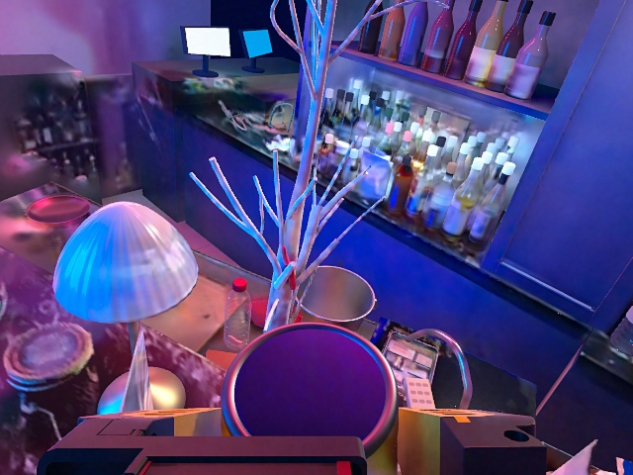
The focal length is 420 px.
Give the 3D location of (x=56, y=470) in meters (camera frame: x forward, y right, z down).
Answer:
(0.092, -0.057, 0.052)

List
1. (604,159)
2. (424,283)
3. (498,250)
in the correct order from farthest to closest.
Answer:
(424,283)
(498,250)
(604,159)

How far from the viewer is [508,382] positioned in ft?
2.690

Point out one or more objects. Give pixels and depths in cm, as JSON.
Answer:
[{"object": "small clear water bottle", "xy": [235, 339], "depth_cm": 96.6}, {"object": "white tree ornament", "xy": [286, 283], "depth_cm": 41.5}, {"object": "mushroom-shaped lamp", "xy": [140, 266], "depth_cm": 39.7}, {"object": "silver tap", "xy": [465, 367], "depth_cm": 49.4}, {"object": "menu stand", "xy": [142, 402], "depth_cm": 42.5}]

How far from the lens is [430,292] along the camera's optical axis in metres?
1.637

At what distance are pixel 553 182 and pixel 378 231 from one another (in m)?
0.679

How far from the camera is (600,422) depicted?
3.956 feet

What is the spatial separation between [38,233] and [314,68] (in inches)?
48.66

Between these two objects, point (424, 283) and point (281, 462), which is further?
point (424, 283)

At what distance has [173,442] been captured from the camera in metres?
0.091

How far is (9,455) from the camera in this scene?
1.621 feet

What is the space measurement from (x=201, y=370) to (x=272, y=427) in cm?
54.9

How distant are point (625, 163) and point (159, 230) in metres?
1.194

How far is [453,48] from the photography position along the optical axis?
54.15 inches

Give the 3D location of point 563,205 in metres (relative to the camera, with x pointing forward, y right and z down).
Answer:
(1.223, 0.726, -0.095)

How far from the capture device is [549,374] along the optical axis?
1408mm

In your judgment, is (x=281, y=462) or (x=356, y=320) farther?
(x=356, y=320)

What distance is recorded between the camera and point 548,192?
48.81 inches
